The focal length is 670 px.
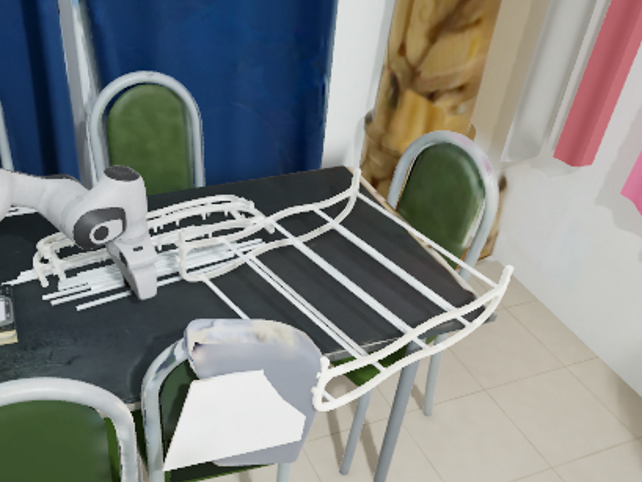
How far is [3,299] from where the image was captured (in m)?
1.379

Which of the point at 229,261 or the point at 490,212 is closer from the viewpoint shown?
the point at 229,261

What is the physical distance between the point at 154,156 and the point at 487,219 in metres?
0.977

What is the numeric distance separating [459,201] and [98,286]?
931 mm

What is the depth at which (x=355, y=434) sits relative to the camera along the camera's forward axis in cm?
182.8

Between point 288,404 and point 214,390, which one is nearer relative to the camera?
point 214,390

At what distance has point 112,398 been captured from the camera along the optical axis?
1004mm

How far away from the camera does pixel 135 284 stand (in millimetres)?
1336

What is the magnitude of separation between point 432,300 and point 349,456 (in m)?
0.603

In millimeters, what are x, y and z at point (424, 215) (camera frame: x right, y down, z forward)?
(278, -64, 1875)

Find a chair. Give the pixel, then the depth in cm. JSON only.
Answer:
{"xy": [33, 445], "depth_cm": 100.4}

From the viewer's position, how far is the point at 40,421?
97.4 cm

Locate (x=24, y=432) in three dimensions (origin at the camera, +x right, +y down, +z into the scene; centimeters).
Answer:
(-45.9, 29.5, 97.8)

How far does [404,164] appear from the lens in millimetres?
1909

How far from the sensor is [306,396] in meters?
1.189

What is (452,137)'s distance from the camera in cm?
178.2

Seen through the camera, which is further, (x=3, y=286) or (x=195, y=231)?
(x=195, y=231)

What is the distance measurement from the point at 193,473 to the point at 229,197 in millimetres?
727
